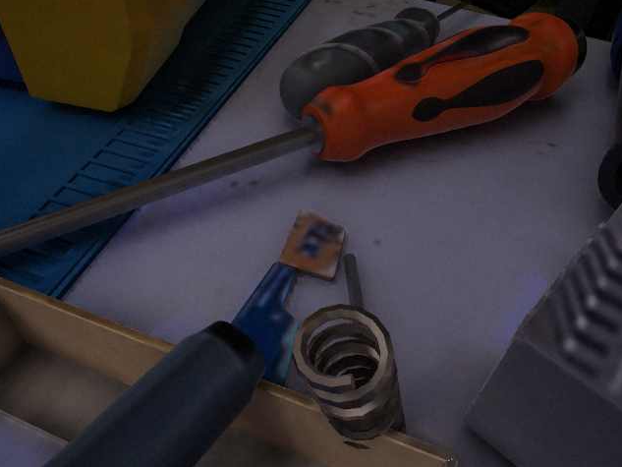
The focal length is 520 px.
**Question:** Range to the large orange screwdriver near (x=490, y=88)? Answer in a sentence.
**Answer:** It's about 6.8 inches away.

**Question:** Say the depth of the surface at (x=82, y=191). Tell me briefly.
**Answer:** Approximately 6.1 inches.

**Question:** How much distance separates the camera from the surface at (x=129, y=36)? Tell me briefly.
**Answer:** Close to 6.0 inches.

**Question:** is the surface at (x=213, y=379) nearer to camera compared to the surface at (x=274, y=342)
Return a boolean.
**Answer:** true

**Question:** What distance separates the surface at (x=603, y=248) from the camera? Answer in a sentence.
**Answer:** It's 3.8 inches away.

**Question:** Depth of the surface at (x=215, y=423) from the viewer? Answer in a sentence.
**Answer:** It's roughly 3.1 inches from the lens.

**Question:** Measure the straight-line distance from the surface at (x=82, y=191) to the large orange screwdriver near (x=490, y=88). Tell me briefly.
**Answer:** Approximately 5.3 inches.

